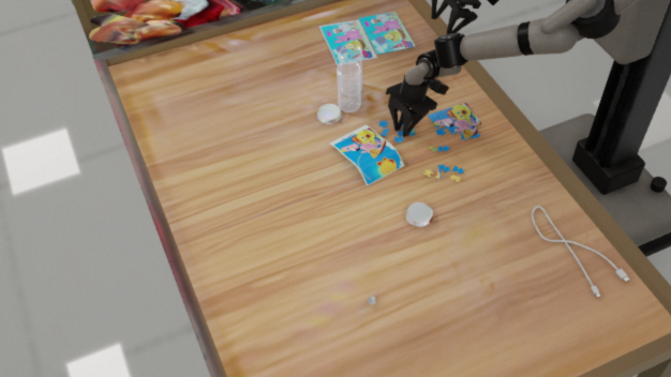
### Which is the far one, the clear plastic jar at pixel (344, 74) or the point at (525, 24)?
Between the clear plastic jar at pixel (344, 74) and the point at (525, 24), the object deeper in the scene is the clear plastic jar at pixel (344, 74).

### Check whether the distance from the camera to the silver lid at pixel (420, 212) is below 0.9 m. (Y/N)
N

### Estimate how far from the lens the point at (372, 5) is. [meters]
From the viewpoint of this photo, the point at (372, 5) is 2.06 m away.

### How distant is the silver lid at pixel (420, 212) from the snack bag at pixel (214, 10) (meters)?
A string stretched from the snack bag at pixel (214, 10) to the silver lid at pixel (420, 212) would measure 0.82 m.

